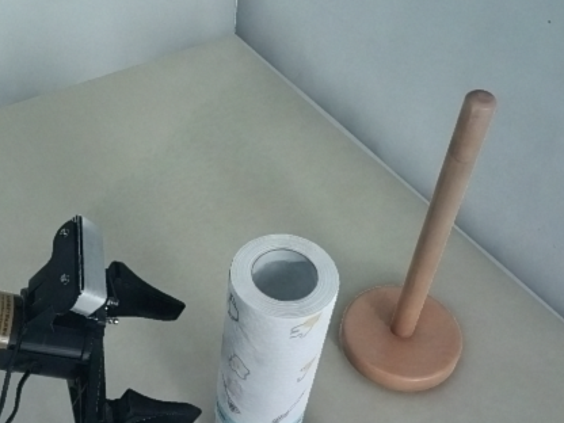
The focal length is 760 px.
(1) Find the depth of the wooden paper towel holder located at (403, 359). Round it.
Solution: about 0.78 m
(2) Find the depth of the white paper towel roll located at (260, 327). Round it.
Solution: about 0.53 m
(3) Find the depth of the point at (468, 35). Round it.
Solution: about 0.85 m
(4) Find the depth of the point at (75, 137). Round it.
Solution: about 1.02 m
